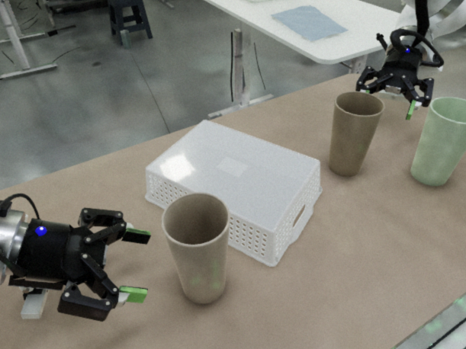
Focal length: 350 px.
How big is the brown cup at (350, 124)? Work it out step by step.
Physical size ≈ 17.1 cm
Opposite edges: (332, 171), (364, 92)
Size in the image = √((364 − 332)² + (171 − 92)²) = 85 px
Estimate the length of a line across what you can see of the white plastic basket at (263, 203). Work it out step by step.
Physical size ≈ 29.6 cm
Opposite edges: (169, 147), (308, 221)
Size in the image = √((308 − 169)² + (221 − 147)²) = 157 px
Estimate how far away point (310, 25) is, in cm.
142.8
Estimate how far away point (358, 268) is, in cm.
54.9
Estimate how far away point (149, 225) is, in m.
0.633
